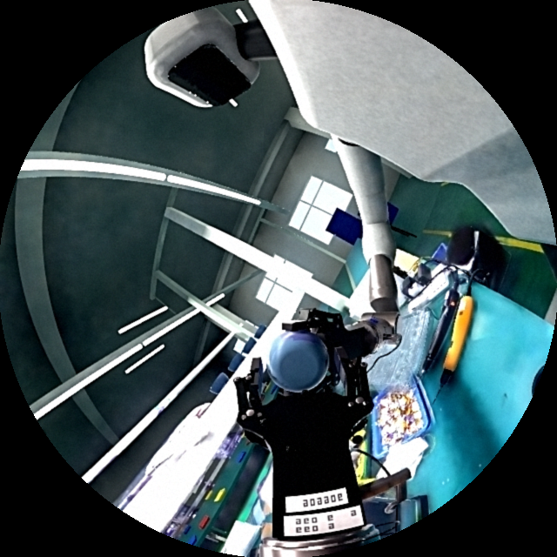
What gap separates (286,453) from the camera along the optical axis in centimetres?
7.5

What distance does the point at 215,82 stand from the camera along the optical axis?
140 millimetres

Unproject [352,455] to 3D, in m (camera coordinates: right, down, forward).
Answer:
(0.212, 0.503, 0.355)

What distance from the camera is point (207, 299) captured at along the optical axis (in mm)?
1903

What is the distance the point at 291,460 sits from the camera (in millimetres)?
70

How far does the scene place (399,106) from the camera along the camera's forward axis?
86mm

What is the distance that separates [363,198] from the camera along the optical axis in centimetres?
40.8

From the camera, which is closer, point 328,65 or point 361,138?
point 328,65

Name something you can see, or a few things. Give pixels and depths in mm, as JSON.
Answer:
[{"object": "dark blue round container", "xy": [302, 350], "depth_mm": 150}, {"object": "orange electric screwdriver", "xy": [465, 318], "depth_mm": 287}, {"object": "blue parts tray", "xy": [376, 435], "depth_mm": 353}, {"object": "black screwdriver", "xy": [447, 305], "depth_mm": 363}]

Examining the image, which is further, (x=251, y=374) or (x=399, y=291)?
(x=399, y=291)

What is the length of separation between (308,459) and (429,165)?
270 mm

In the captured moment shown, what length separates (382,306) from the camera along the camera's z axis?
1.252 ft

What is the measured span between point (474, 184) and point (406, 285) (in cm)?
52.4

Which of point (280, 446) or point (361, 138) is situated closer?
point (280, 446)

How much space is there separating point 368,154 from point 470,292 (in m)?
0.41

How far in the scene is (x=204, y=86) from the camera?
0.14 metres

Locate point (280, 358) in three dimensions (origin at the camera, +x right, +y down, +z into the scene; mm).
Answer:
(2, 66, 150)
